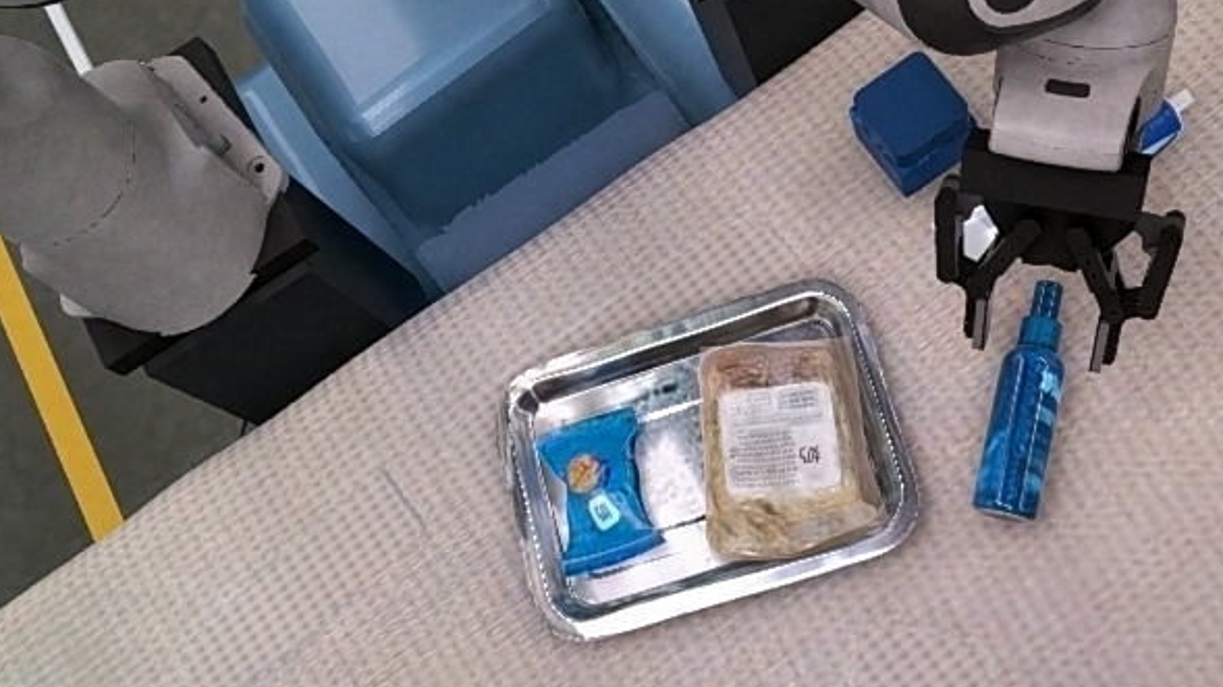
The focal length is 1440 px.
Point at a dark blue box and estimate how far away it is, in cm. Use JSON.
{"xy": [906, 138], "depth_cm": 93.0}
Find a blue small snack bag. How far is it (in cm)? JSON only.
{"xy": [619, 530], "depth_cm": 93.0}
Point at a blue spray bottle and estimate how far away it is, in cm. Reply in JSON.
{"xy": [1020, 378], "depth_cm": 88.8}
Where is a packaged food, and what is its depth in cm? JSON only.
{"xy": [796, 461], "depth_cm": 89.2}
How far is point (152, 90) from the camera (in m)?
1.007
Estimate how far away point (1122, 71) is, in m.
0.701
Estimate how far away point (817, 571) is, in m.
0.899
